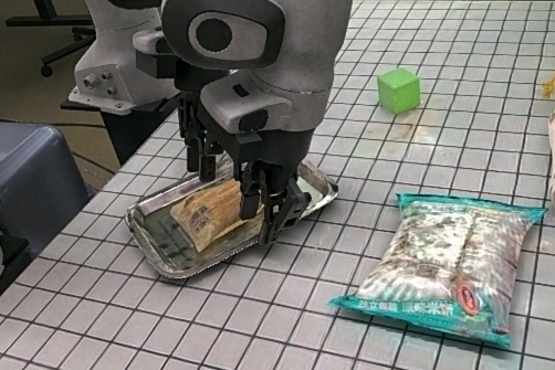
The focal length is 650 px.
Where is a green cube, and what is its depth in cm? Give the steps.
Location: (404, 82)
Endpoints: (397, 68), (401, 112)
Apparent size = sqrt((401 - 397)^2 + (112 - 68)^2) = 44 px
Real size: about 7.0 cm
Depth = focal length * real size / apparent size = 650 * 7.0 / 44 = 103.4 cm
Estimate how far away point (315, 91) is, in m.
0.639
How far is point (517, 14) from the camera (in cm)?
122.2
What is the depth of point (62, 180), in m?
1.096
